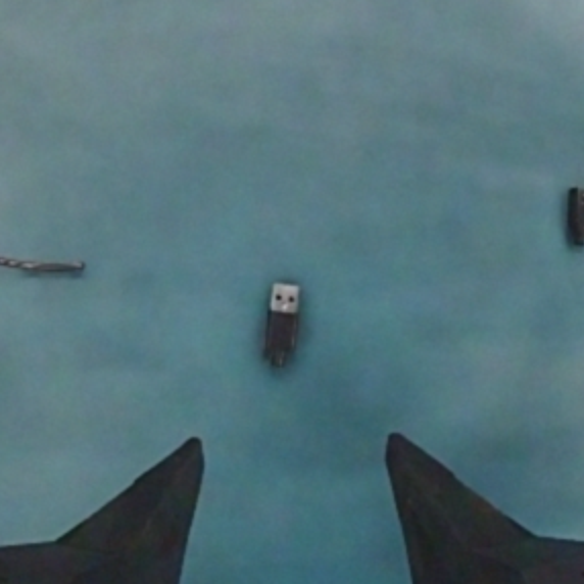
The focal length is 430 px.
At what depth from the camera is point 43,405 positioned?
180mm

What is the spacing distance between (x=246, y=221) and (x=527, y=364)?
176mm

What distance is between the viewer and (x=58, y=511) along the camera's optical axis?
7.04 inches

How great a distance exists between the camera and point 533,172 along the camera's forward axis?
228 mm

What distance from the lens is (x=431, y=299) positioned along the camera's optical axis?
0.214 m

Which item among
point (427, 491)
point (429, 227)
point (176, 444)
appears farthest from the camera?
point (429, 227)

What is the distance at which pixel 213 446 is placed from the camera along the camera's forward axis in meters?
0.194

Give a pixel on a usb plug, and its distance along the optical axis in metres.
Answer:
[288, 325], 0.194 metres

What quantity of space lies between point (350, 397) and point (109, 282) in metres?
0.127

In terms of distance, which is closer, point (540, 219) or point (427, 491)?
point (427, 491)

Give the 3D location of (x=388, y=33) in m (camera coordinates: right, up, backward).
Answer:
(0.055, 0.148, -0.214)

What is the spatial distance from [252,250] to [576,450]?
0.802 feet

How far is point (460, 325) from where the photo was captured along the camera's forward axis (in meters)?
0.216

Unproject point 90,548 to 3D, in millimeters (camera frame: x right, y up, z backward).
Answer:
(-44, -54, -75)

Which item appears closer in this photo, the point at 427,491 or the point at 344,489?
the point at 427,491

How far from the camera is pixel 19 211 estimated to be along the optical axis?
18.0cm

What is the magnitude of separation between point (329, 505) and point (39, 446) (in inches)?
5.96

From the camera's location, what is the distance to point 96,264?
0.187 metres
